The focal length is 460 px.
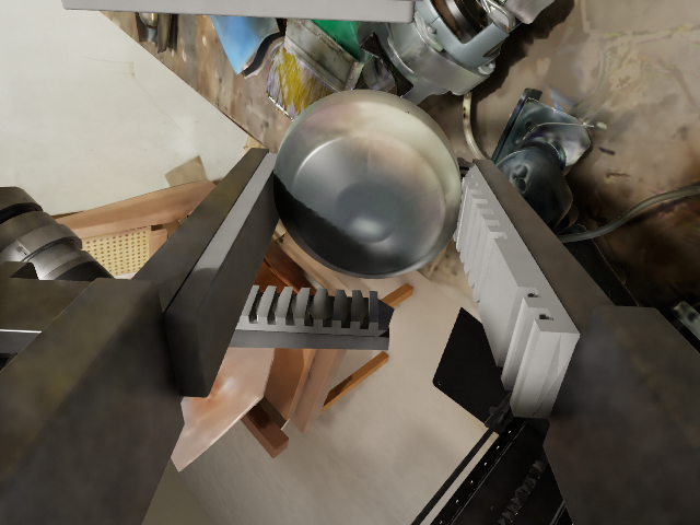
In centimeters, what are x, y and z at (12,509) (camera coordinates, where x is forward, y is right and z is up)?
(2.6, -1.9, -1.4)

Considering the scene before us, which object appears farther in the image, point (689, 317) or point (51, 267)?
point (51, 267)

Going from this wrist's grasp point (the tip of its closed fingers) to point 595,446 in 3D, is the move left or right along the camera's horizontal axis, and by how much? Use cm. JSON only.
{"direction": "right", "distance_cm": 1.8}

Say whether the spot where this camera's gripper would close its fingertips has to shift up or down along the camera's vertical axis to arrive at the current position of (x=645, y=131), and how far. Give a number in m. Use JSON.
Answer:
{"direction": "up", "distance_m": 0.061}

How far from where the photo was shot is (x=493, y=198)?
75 mm

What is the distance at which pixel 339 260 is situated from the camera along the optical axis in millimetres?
85

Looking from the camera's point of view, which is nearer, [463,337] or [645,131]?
[645,131]

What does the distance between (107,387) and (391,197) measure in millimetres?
53

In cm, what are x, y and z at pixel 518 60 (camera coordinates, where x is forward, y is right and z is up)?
(30.7, 11.2, 13.3)

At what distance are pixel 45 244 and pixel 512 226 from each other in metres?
0.376

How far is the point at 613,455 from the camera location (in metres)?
0.039

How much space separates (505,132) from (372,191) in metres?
0.253

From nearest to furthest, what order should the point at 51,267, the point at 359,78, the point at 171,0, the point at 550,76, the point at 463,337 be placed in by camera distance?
the point at 171,0, the point at 550,76, the point at 51,267, the point at 359,78, the point at 463,337

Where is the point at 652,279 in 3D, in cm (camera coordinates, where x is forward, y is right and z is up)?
(30.0, 19.5, -1.1)

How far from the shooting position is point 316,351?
3.635 ft

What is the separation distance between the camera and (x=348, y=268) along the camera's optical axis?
8.6 cm

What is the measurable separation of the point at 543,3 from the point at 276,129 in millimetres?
310

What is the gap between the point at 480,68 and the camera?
28.0cm

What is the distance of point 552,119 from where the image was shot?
0.280 metres

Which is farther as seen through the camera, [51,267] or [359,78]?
[359,78]

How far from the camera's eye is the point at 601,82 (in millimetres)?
280

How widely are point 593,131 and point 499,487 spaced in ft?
1.917

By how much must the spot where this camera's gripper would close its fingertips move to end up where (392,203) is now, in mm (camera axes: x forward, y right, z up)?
(-17, 3, -6)

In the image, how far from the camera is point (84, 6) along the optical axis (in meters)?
0.071

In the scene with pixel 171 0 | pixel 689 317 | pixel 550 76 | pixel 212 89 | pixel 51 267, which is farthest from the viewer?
pixel 212 89

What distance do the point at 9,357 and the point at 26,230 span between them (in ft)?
0.926

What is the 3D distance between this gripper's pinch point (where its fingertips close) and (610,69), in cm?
25.3
